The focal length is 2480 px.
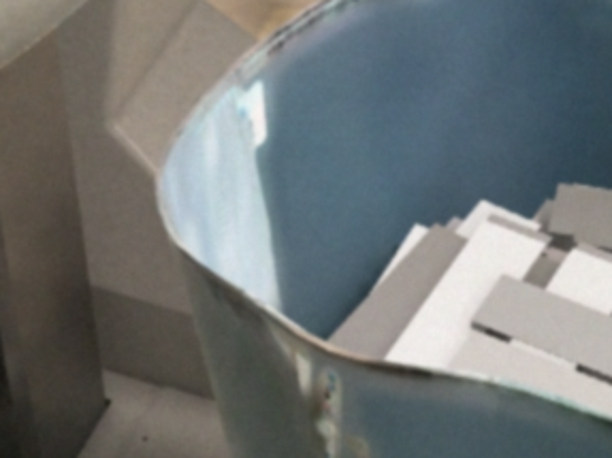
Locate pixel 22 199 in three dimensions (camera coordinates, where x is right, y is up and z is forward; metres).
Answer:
(-0.198, 0.021, 1.738)

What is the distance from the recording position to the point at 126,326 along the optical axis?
1987mm

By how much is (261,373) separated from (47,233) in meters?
0.72

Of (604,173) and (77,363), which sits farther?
(77,363)

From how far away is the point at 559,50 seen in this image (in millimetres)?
1277

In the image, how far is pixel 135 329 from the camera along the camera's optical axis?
1.99 metres

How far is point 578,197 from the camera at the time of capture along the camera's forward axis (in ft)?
4.29

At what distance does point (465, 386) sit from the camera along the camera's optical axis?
102.6 centimetres

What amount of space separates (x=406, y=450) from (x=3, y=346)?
2.589 ft

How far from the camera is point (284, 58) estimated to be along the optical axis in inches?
47.41

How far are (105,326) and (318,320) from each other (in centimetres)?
71.5

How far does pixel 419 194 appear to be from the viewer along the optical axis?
1314 mm

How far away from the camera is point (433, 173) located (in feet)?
4.30

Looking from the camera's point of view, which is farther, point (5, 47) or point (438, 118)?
point (438, 118)

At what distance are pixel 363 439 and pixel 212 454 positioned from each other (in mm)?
918

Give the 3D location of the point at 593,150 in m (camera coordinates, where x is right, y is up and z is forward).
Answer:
(0.156, 0.043, 1.338)
